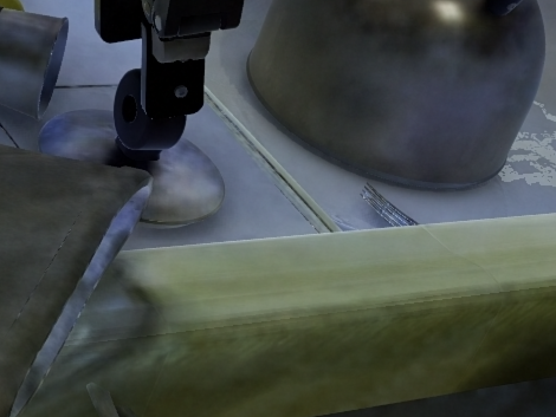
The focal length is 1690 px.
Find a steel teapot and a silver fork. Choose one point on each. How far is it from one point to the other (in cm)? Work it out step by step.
Steel teapot: pixel (350, 45), depth ≈ 106.7 cm
Silver fork: pixel (401, 221), depth ≈ 105.8 cm
Difference in the image plane ≈ 11.6 cm
Depth difference = 106.7 - 105.8 = 0.9 cm
Distance = sqrt(difference in the image plane^2 + depth difference^2) = sqrt(11.6^2 + 0.9^2) = 11.6 cm
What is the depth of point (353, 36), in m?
1.066
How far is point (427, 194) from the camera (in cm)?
110.5
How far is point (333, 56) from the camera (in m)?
1.075
